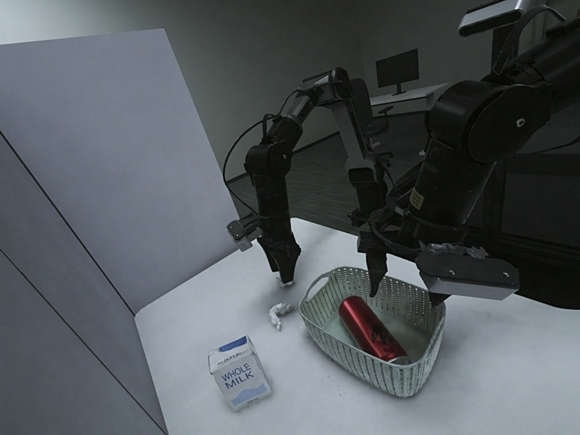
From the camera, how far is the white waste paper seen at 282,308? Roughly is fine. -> Around 56 cm.
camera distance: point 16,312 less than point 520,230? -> yes
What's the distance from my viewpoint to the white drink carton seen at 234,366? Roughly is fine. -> It's 38 cm away.
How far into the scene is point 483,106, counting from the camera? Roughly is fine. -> Approximately 20 cm.
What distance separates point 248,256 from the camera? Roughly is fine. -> Estimated at 84 cm.
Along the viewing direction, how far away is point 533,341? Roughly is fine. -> The camera is 39 cm from point 533,341.
